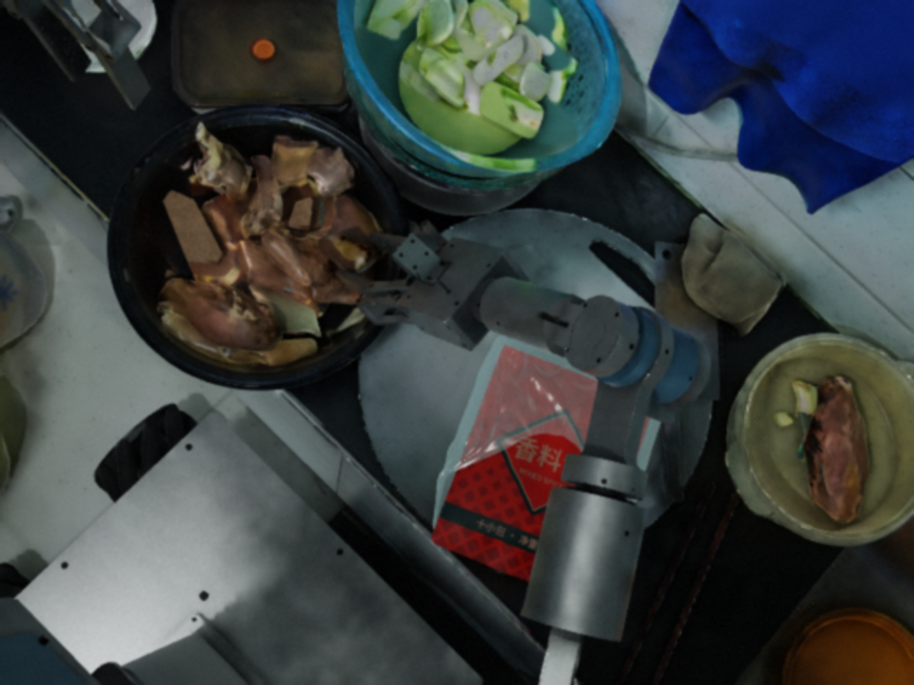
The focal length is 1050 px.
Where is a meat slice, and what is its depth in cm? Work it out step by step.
Position in the image: (336, 249)
Edges: (318, 240), (372, 264)
Span in pixels = √((372 - 318)² + (264 - 240)²) = 59 px
Actual span ≈ 6.0 cm
Depth = focal length · actual span / span in pixels = 1050 · 6.0 / 59 = 106.8 cm
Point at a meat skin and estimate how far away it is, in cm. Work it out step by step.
Position in the image: (300, 150)
Edges: (269, 159), (308, 165)
Span in pixels = √((308 - 269)² + (165 - 159)²) = 39 px
Actual span ≈ 4.1 cm
Depth = focal length · actual span / span in pixels = 1050 · 4.1 / 39 = 110.4 cm
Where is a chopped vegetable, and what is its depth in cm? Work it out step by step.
Position in the image: (494, 57)
Edges: (474, 81), (522, 39)
Span in pixels = √((522 - 474)² + (81 - 39)²) = 64 px
Actual span ≈ 6.6 cm
Depth = focal length · actual span / span in pixels = 1050 · 6.6 / 64 = 108.3 cm
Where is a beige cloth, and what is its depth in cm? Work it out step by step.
Position in the image: (711, 274)
Edges: (687, 247), (768, 307)
Span in pixels = √((768 - 687)² + (307 - 247)²) = 101 px
Actual span ≈ 10.8 cm
Depth = focal length · actual span / span in pixels = 1050 · 10.8 / 101 = 112.3 cm
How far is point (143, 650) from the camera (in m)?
1.449
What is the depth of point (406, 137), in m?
0.946
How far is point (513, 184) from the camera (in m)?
0.987
